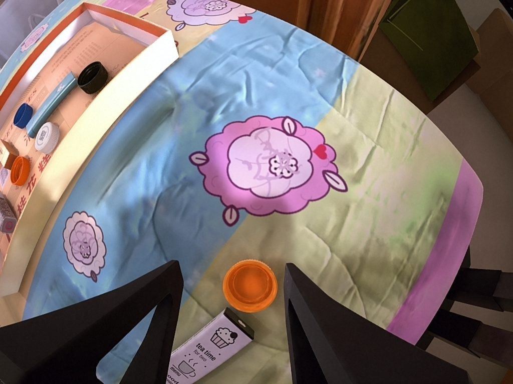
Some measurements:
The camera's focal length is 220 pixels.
To aim at the blue bottle cap at pixel [22, 111], where should the TCP go, across and up or down (centimeters)? Answer in a sentence. Go 28.4 centimetres left and 10.3 centimetres up.
Which side of the fingers is the black bottle cap at pixel [91, 72] on, and how far over (centimeters)? Tell me briefly. Best guess: 15.3 centimetres left.
In this wrist-cam shot, is the white bottle cap at pixel [47, 135] on the left or the right side of the fingers? Tell me briefly. Looks like left.
How far forward along the gripper's axis does the black bottle cap at pixel [91, 72] sit relative to the gripper's fingertips (centimeters)? Tell me briefly. Close to 11.9 centimetres.
From the jaws, how far left or right is the teal rectangular case at pixel [69, 79] (centimeters)? Tell me briefly. 18.1 centimetres left, approximately.
